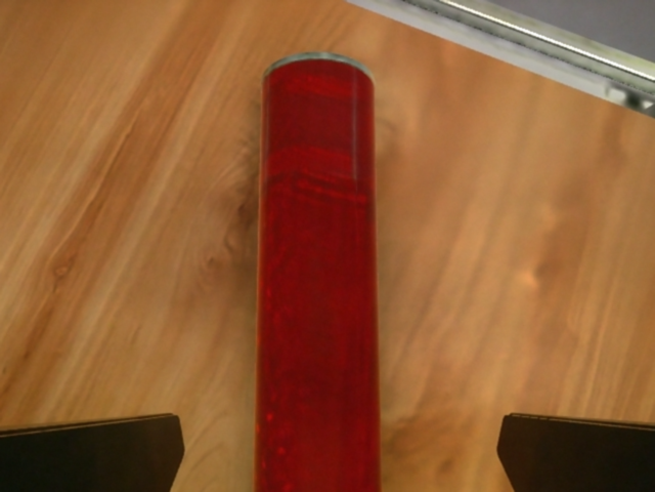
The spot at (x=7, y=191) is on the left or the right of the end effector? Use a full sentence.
The spot at (x=7, y=191) is positioned to the gripper's left.

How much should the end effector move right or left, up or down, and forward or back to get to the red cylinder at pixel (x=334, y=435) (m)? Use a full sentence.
Relative to the gripper's fingertips, the red cylinder at pixel (x=334, y=435) is positioned 0.001 m to the left, 0.013 m down and 0.011 m forward.

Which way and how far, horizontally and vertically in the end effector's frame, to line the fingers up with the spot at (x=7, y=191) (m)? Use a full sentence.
To center the spot at (x=7, y=191) on the tool axis, the gripper moves 0.127 m to the left and 0.036 m up.

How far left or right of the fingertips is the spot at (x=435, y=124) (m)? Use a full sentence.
The sideways correction needed to align the end effector with the spot at (x=435, y=124) is 0.041 m to the right.

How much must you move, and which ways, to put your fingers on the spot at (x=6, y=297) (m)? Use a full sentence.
In gripper coordinates, the offset from the fingertips to the spot at (x=6, y=297) is 0.123 m to the left, 0.001 m up and 0.062 m forward.

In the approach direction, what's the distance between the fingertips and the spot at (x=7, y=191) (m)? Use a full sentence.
The spot at (x=7, y=191) lies ahead of the gripper tips, along the gripper axis, by 0.082 m.

